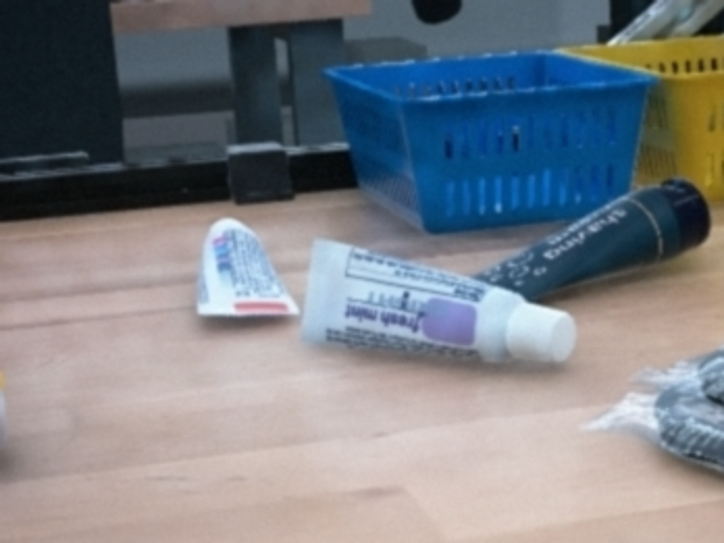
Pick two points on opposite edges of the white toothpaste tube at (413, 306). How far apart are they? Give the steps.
Physical span ≈ 2.7 cm
Edges: (407, 351), (420, 266)
Apparent span = sqrt((420 - 407)^2 + (351 - 266)^2) = 86 px
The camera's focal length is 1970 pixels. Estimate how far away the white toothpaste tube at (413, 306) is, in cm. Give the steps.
Depth = focal length * physical span / apparent span = 1970 * 2.7 / 86 = 61.8 cm
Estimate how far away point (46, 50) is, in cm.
212.1
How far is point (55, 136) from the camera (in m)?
2.131
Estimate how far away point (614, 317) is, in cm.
66.3
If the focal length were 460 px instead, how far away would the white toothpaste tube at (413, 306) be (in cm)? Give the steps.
Depth = focal length * physical span / apparent span = 460 * 2.7 / 86 = 14.4 cm
